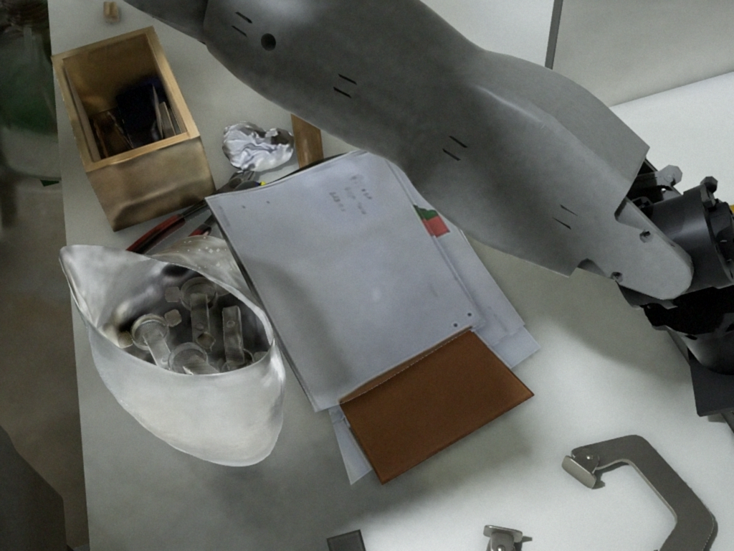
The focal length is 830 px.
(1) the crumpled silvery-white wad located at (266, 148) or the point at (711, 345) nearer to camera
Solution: the point at (711, 345)
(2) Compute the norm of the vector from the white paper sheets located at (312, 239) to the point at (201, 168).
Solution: about 146 mm
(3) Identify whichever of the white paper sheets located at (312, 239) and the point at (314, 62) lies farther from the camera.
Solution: the white paper sheets located at (312, 239)
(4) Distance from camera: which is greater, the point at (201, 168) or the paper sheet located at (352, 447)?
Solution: the point at (201, 168)
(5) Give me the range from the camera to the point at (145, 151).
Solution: about 769 mm
